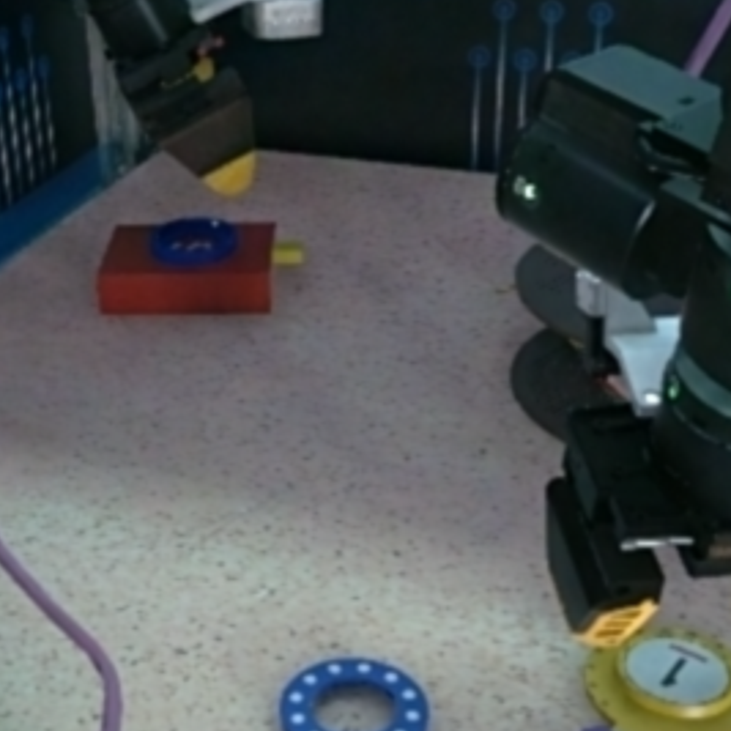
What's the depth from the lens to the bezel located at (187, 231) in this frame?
Approximately 954mm.

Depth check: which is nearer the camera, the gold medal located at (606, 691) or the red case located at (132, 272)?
Pretty sure it's the gold medal.

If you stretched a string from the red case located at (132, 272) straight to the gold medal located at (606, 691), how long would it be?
approx 442mm

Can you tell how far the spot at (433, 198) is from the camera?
It's roughly 1088mm from the lens.

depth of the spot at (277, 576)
I'd estimate 666mm.

